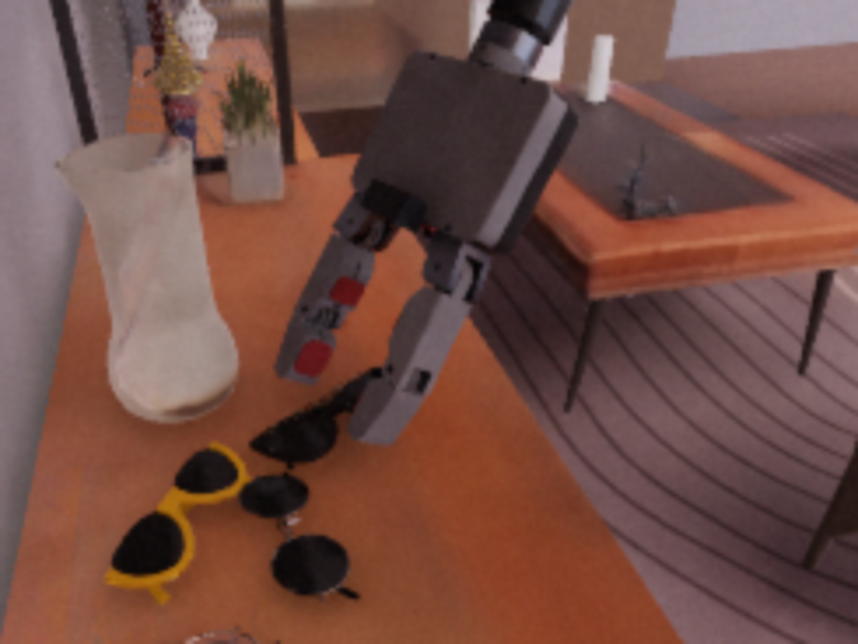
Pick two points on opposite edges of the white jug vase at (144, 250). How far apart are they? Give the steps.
Physical size ~ 21.6 cm
Edge pixels: (120, 137), (181, 419)
Apparent size = sqrt((181 - 120)**2 + (419 - 137)**2) = 289 px
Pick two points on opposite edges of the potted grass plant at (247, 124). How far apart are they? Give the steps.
Physical size ~ 16.8 cm
Edge pixels: (240, 63), (258, 202)
Apparent size = sqrt((258 - 240)**2 + (202 - 63)**2) = 140 px
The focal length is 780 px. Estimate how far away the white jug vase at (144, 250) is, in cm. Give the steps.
Depth = focal length * physical size / apparent size = 780 * 21.6 / 289 = 58.3 cm
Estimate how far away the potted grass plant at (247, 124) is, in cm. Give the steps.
Depth = focal length * physical size / apparent size = 780 * 16.8 / 140 = 93.6 cm
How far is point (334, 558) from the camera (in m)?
0.497
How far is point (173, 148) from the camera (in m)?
0.577
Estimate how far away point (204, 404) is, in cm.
62.2
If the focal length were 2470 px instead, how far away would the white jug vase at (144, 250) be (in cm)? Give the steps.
Depth = focal length * physical size / apparent size = 2470 * 21.6 / 289 = 184.6 cm
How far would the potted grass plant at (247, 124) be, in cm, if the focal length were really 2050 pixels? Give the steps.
Depth = focal length * physical size / apparent size = 2050 * 16.8 / 140 = 246.0 cm
